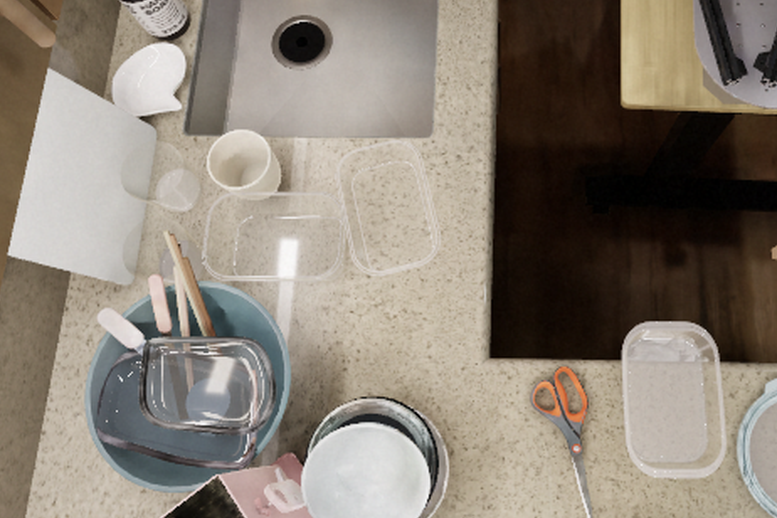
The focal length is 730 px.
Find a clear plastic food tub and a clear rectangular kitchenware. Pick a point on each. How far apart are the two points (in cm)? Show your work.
Clear plastic food tub: at (653, 354), depth ≈ 103.4 cm
Clear rectangular kitchenware: at (234, 382), depth ≈ 93.2 cm
Difference in the image plane ≈ 55.6 cm
Depth difference = 103.4 - 93.2 = 10.2 cm
Total distance = √(difference in the image plane² + depth difference²) = √(55.6² + 10.2²) = 56.5 cm
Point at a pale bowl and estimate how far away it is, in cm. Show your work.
Position in the image: (380, 491)
Edges: (309, 511), (421, 455)
Span in pixels = √((421 - 309)² + (511 - 455)²) = 125 px
Actual span ≈ 15.1 cm
Distance = focal length × actual span / span in pixels = 730 × 15.1 / 125 = 88.2 cm
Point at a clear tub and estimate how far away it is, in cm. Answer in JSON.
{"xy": [399, 187], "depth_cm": 112.0}
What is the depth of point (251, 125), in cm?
132.3
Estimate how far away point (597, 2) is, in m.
2.194
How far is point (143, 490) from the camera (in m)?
0.997
